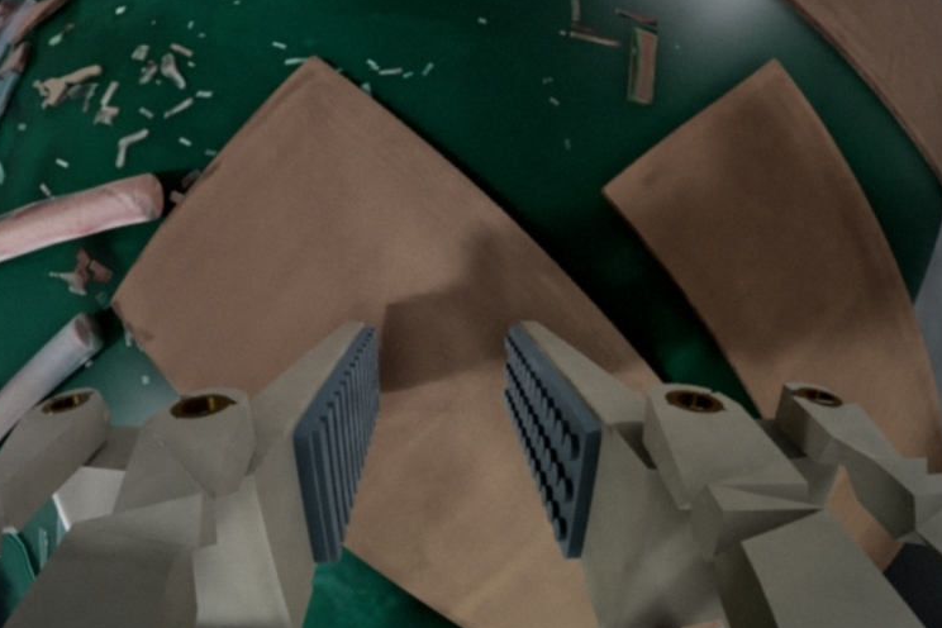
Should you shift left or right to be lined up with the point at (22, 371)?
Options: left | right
left
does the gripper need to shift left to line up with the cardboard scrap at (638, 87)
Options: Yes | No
No
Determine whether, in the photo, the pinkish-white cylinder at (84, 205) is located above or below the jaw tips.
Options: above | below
above
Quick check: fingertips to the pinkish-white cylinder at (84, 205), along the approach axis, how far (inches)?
0.6 inches
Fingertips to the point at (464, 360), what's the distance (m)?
0.012 meters
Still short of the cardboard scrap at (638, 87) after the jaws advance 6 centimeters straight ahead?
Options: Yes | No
No
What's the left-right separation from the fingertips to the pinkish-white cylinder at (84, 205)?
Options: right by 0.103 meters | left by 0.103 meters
left by 0.103 meters
